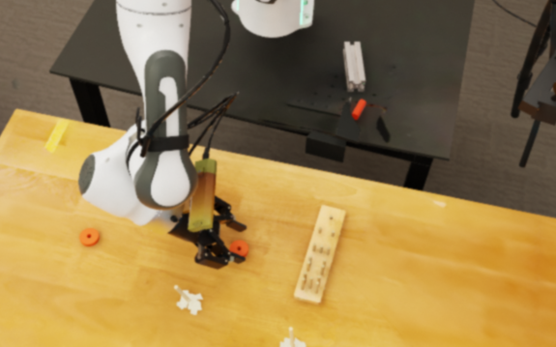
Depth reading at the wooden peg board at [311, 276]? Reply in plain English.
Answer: Close to 4.3 ft.
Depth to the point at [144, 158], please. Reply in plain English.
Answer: Estimated at 3.6 ft.
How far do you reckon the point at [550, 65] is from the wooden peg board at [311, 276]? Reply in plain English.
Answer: Looks like 1.8 ft.
